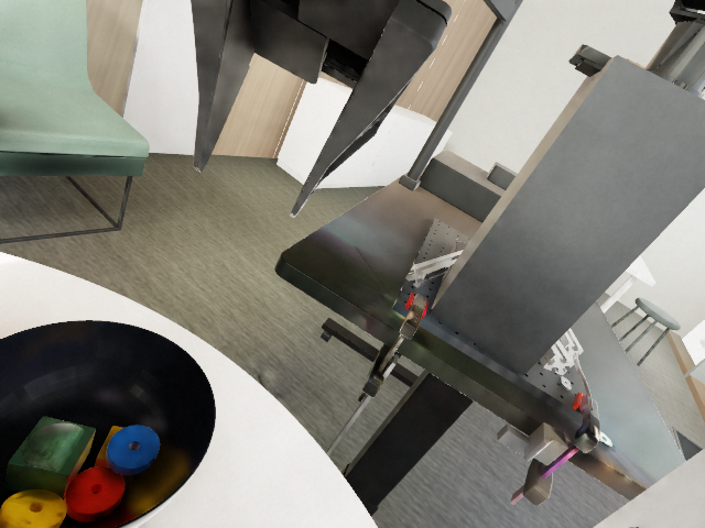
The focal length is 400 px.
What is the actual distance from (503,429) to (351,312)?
0.22m

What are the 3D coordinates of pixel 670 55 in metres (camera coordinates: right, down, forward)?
(0.317, -0.209, 0.397)

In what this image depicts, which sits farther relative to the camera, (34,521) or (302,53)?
(34,521)

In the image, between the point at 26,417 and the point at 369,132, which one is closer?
the point at 369,132

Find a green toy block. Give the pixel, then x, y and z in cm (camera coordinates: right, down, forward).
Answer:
(53, 473), at (-20.1, 14.1, 26.7)

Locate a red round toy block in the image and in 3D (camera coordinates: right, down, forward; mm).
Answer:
(100, 503), at (-177, 168, 279)

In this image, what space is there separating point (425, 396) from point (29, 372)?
0.46 meters

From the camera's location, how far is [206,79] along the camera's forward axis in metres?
0.19

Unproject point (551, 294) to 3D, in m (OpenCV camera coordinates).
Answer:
(0.230, 0.035, 0.460)

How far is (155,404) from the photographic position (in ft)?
1.17

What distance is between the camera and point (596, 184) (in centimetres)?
41.0

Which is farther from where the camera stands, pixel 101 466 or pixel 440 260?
pixel 440 260

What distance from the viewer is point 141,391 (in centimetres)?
35.9

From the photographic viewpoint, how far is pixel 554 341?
18.71 inches

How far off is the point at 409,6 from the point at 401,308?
39.9cm

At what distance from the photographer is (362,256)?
608mm

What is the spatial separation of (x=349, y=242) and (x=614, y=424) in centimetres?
44.4

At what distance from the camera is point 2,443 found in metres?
0.29

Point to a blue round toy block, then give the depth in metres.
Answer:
(149,452), 0.309 metres

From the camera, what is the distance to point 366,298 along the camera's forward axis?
51.2cm
